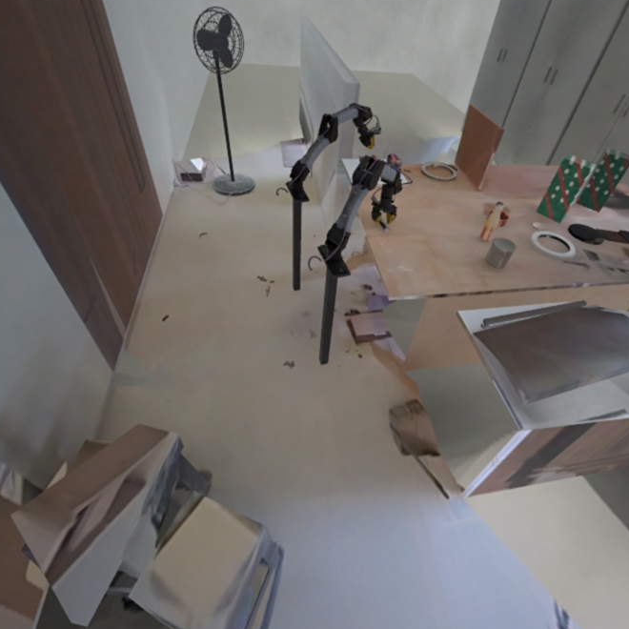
[request] Need to know the nearer one: pixel <478, 337> or the green box at pixel <571, 181>. Answer in a sentence.
[reply] Comparing pixel <478, 337> with the green box at pixel <571, 181>, the nearer to the camera is pixel <478, 337>.
[request] For this photo, is pixel <265, 584> or pixel <192, 570> closer to the camera? Answer in a sentence.
[reply] Pixel <265, 584> and pixel <192, 570> differ in depth, and the closer of them is pixel <192, 570>.
[request] What distance separates pixel <566, 343> from the camera? Tell me briefly.
[reply] The z-distance from the camera to pixel <566, 343> is 1.26 meters.
[request] What is the direct line distance between pixel <192, 570> and the green box at pixel <571, 181>? Answer in a sentence.
[reply] The segment joining pixel <192, 570> and the green box at pixel <571, 181> has a length of 2.23 meters.
